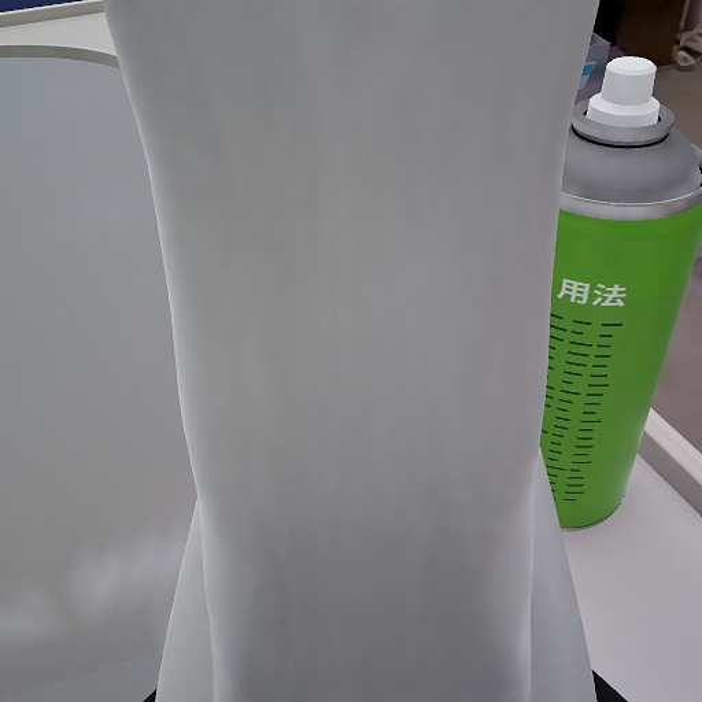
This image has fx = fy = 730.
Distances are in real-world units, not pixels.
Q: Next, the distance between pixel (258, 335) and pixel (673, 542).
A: ~31.8 cm
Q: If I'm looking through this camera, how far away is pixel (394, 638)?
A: ~4.4 cm
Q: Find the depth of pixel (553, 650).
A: ~7.5 cm
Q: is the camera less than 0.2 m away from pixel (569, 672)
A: yes
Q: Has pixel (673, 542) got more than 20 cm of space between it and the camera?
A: yes
